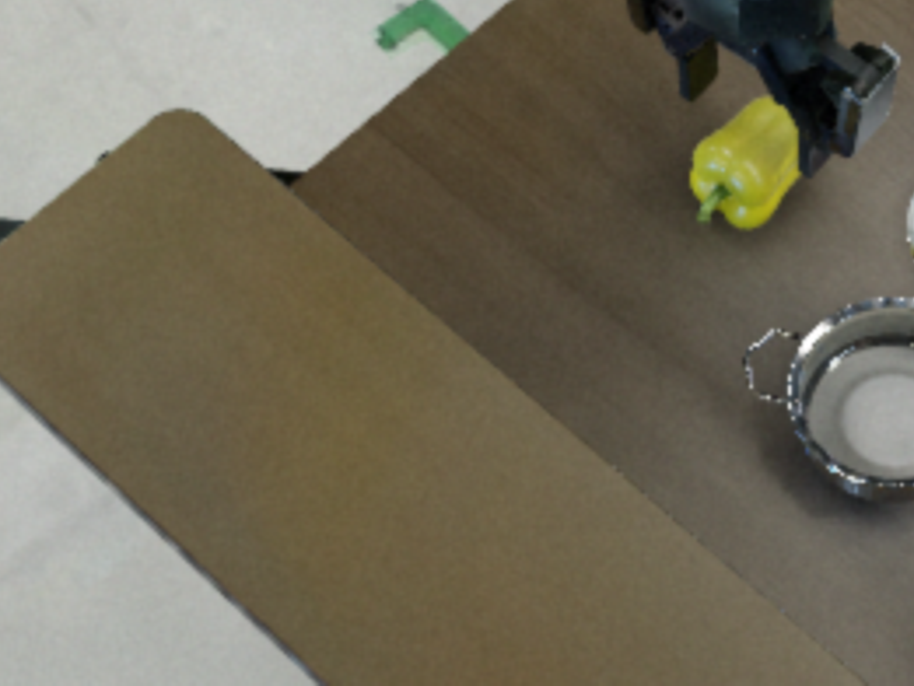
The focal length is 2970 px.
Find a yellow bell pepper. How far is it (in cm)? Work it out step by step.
Position in the image: (744, 159)
Endpoints: (745, 105), (745, 227)
Size in pixels = 227 - 105 = 122 px
Real size ≈ 6.0 cm
Depth = focal length * real size / size in pixels = 2970 * 6.0 / 122 = 146.1 cm
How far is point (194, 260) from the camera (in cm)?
130.6
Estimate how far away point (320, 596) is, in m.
1.22
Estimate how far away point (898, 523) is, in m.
1.37
